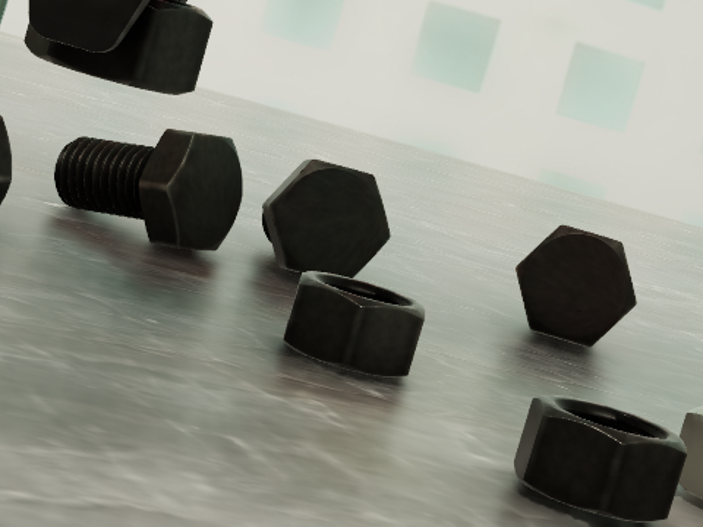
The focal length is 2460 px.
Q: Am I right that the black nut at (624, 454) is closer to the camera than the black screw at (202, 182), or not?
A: yes
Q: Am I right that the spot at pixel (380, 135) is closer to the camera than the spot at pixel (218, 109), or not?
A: no
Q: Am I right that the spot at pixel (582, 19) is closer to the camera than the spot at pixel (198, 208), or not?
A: no
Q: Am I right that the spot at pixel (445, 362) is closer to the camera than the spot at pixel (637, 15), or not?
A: yes
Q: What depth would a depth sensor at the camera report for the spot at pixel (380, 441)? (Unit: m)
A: 0.344 m
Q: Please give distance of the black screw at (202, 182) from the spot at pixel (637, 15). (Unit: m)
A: 0.510 m
